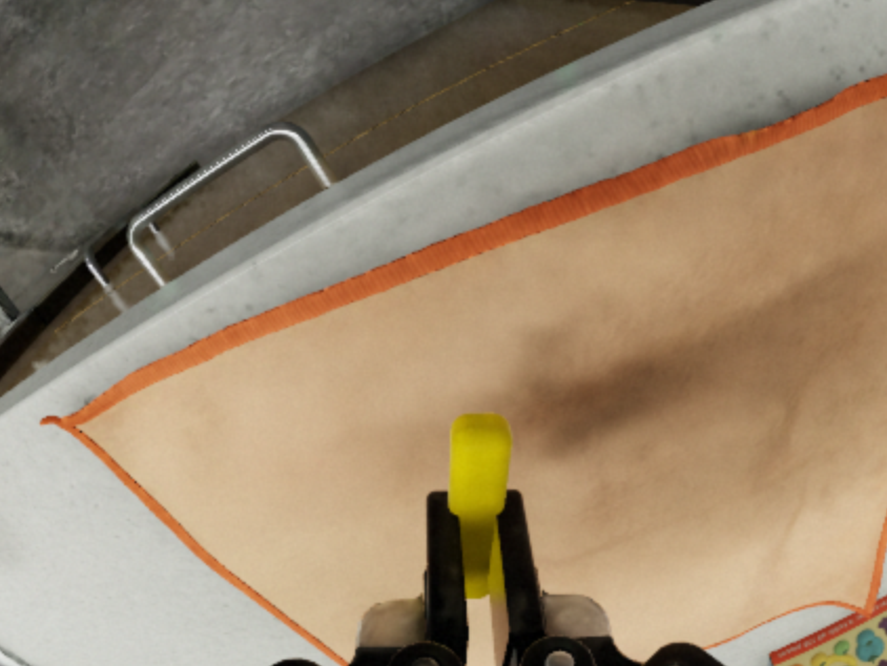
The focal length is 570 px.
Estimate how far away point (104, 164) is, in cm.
101.6
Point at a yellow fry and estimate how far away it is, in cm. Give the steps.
Location: (482, 498)
Edge pixels: (447, 504), (504, 506)
Span in the image = √((504 − 447)² + (506 − 504)²) = 57 px
True span ≈ 1.1 cm
Depth = focal length × true span ÷ span in the image = 570 × 1.1 ÷ 57 = 11.0 cm
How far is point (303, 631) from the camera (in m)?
0.222
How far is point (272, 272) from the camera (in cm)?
13.7
